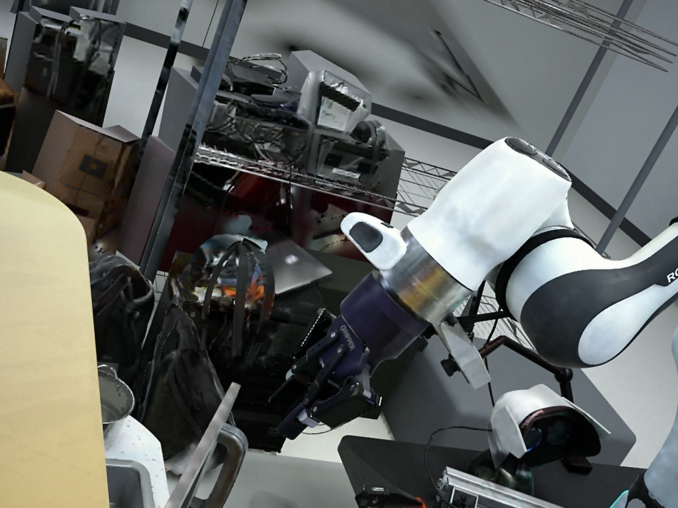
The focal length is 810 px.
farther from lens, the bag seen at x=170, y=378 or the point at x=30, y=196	The bag seen at x=170, y=378
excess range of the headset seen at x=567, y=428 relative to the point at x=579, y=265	0.6 m
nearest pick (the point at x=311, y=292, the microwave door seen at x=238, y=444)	The microwave door seen at x=238, y=444
